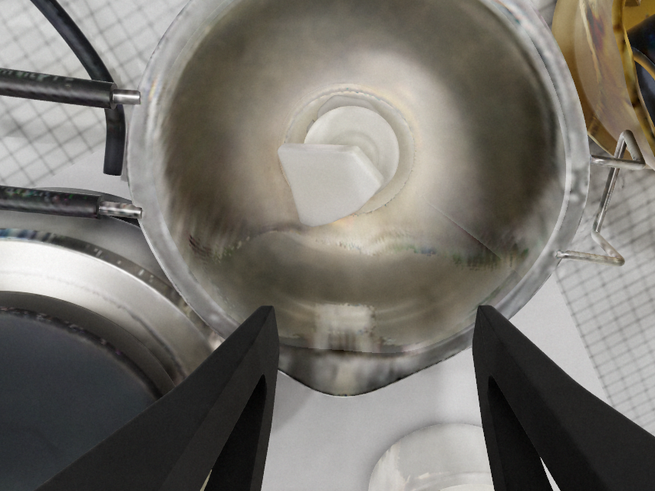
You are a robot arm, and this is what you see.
* **gripper lateral delta to the off-white wedge:** Left by 1.3 cm.
* **the surface at column 620, row 57 left-right offset relative to the gripper:** Right by 6.9 cm.
* **gripper advance needed to reach the off-white wedge:** 6.5 cm.
